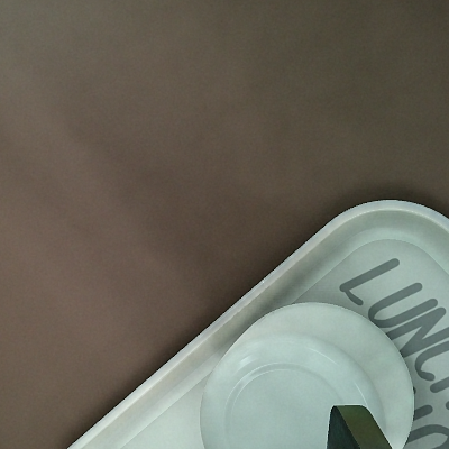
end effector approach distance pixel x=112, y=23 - 23.2 centimeters
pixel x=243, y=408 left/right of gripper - right
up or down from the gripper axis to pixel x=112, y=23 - up
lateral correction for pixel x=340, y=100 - right by 9.5 centimeters
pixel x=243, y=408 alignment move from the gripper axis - right by 3.9 centimeters, down by 3.5 centimeters
